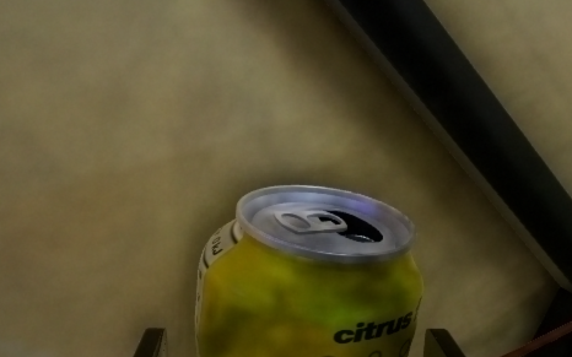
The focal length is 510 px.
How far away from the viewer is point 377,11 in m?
0.161

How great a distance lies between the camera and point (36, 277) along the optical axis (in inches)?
6.33

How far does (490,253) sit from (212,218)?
0.134 metres

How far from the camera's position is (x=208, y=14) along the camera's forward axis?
0.156 metres

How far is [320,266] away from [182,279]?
0.069 metres

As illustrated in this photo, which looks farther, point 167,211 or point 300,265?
point 167,211

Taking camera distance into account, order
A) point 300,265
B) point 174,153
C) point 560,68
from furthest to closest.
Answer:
point 560,68 → point 174,153 → point 300,265

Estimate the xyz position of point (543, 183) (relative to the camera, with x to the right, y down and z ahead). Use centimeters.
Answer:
(10.3, 0.2, 21.1)

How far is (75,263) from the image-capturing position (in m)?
0.164

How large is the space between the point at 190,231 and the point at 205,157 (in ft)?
0.088

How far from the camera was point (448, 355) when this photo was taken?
0.499ft

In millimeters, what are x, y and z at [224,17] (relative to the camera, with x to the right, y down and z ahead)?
(-19, -49, 158)

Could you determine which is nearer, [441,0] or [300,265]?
[300,265]

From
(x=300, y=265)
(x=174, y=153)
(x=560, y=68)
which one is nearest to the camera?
(x=300, y=265)

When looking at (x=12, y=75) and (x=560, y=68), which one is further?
(x=560, y=68)

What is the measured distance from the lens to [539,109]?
0.219 meters

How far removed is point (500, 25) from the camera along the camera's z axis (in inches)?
7.78

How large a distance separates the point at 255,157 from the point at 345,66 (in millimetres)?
44

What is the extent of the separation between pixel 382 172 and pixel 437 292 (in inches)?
2.80

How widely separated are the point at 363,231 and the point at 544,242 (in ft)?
0.321

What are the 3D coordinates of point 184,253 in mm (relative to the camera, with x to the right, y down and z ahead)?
(-36, 27, 178)

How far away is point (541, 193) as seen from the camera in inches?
8.38

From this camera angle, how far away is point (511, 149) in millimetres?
199
